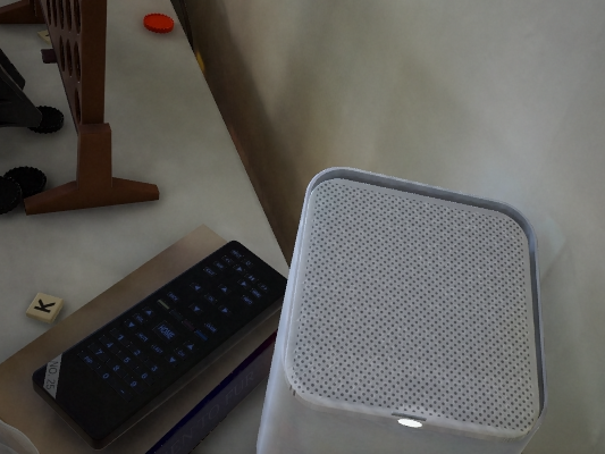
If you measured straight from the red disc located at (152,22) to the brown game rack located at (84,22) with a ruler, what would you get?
I get 30.9 cm.
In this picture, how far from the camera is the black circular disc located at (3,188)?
52.9 cm or so.
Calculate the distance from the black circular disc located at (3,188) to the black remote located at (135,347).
~20.1 cm
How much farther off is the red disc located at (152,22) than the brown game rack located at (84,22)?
Close to 29.6 cm.
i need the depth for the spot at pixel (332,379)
Roughly 25.3 cm from the viewpoint.
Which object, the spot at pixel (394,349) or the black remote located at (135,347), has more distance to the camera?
The black remote located at (135,347), I'd say.
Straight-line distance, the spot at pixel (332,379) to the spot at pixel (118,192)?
~33.9 cm
